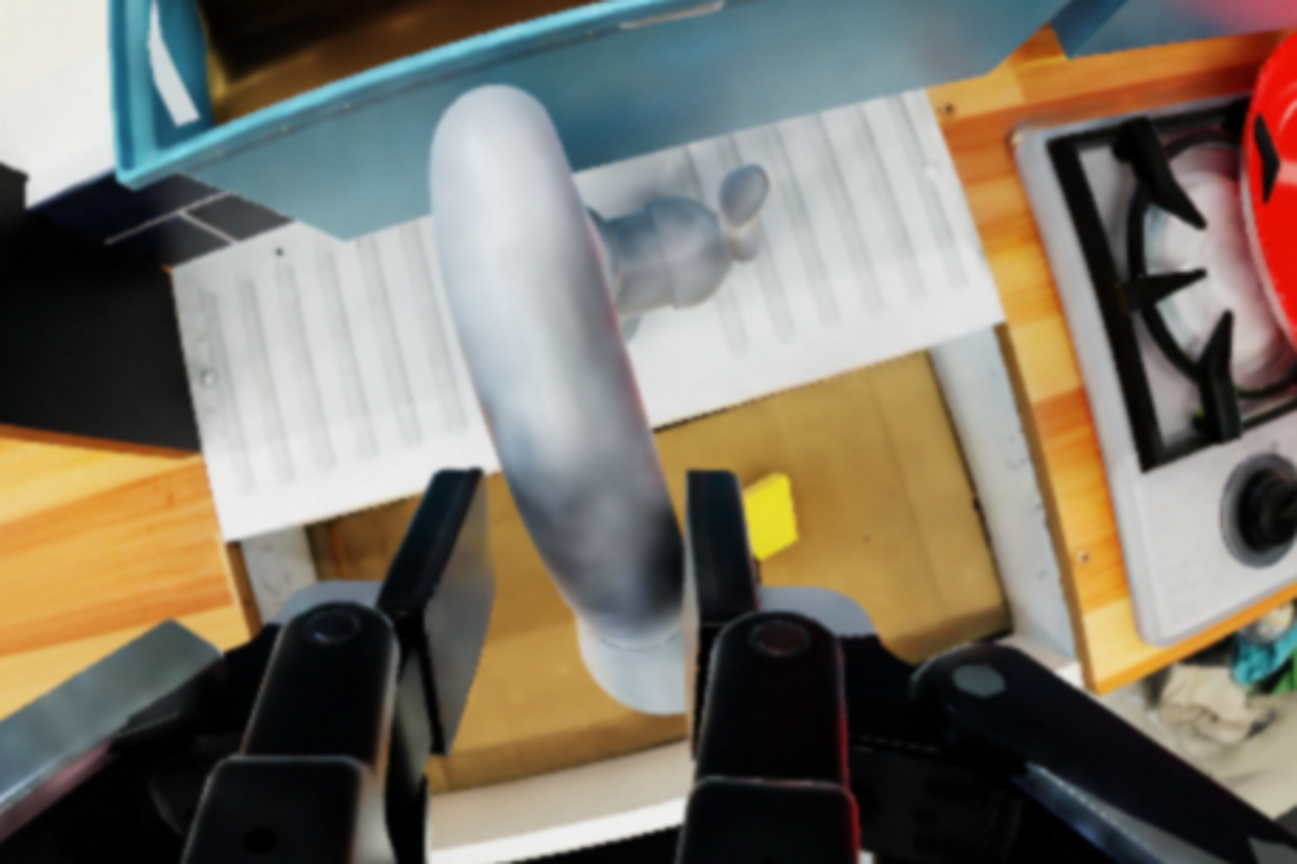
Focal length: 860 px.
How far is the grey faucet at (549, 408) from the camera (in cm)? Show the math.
Real size ≈ 1.9 cm
Edge pixels: (484, 426), (636, 385)
Size in the image = √((636 − 484)² + (426 − 385)²) = 157 px
Distance from the camera = focal length × real size ÷ size in the image = 860 × 1.9 ÷ 157 = 10.4 cm
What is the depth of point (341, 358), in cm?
31.8
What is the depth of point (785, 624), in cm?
7.6
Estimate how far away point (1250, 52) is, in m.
0.33
